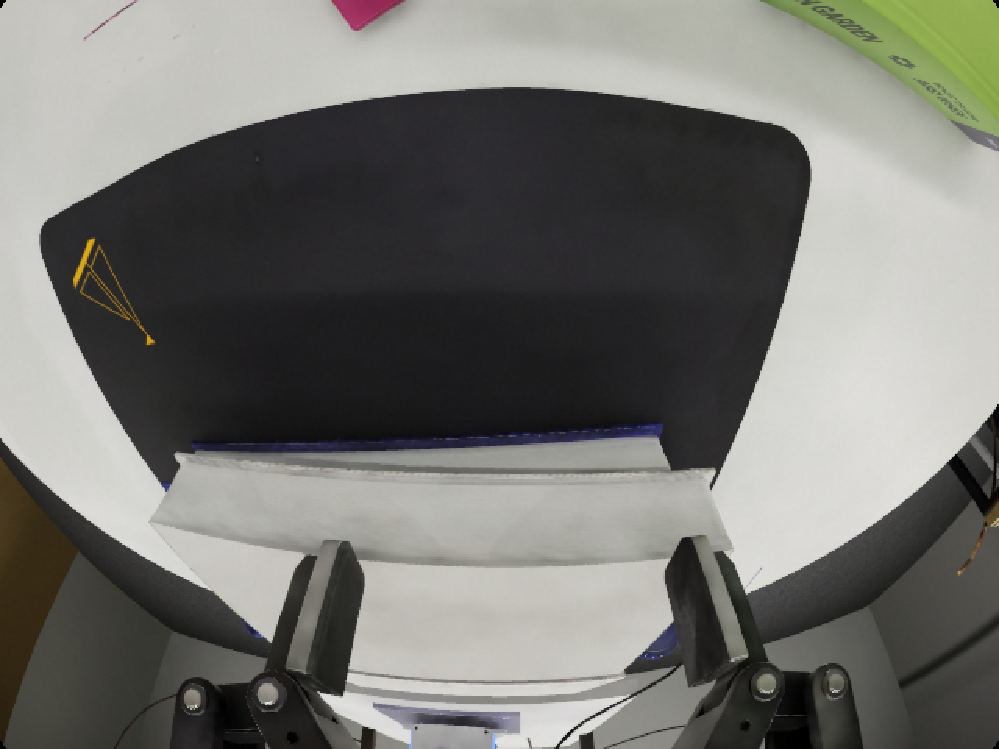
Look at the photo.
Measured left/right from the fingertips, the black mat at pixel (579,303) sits 2.6 centimeters right.
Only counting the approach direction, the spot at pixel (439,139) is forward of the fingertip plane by 7.3 centimeters.
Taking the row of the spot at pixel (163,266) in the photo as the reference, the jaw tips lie below it.
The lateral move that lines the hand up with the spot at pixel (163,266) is 15.2 centimeters left.
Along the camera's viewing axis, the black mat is 15.7 centimeters out.
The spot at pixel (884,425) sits 27.2 centimeters from the gripper's fingertips.
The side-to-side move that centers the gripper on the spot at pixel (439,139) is 2.4 centimeters left.
